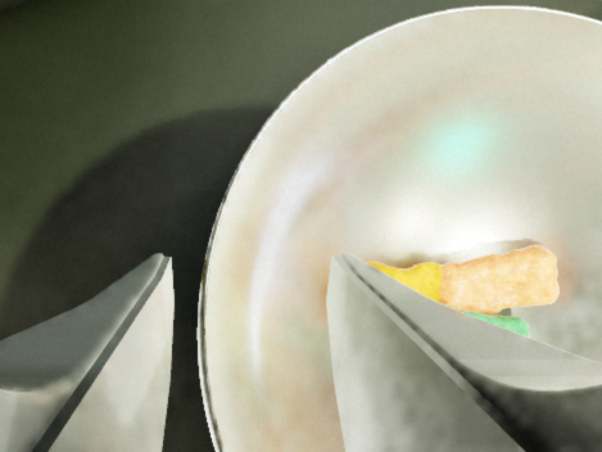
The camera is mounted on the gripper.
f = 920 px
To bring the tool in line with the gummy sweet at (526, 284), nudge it right.
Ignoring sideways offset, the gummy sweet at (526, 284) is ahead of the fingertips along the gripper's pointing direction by 0.041 m.
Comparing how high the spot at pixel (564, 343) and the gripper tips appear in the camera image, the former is lower.
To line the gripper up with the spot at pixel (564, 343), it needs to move 0.073 m to the right.
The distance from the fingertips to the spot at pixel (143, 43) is 0.101 m.
